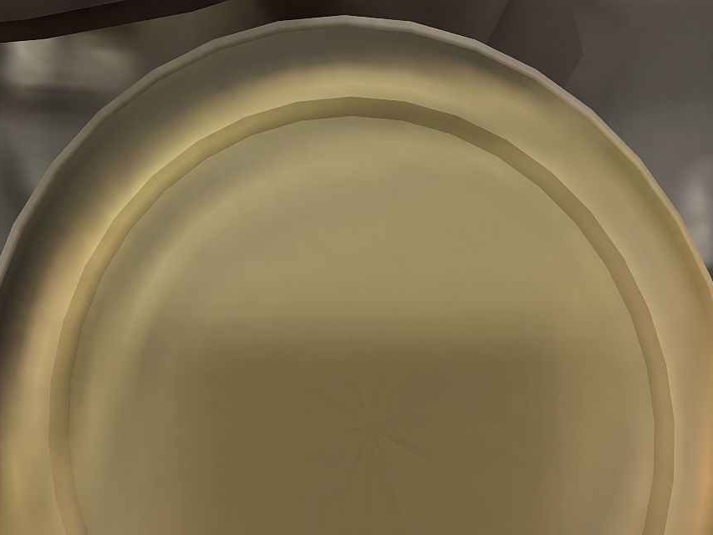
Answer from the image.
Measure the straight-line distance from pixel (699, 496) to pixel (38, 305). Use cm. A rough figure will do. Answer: 4 cm
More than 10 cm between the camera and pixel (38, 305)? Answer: No
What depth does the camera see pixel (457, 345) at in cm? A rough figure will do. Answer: 6 cm
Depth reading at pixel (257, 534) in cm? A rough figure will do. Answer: 6 cm
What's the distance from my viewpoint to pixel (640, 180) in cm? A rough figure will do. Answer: 6 cm
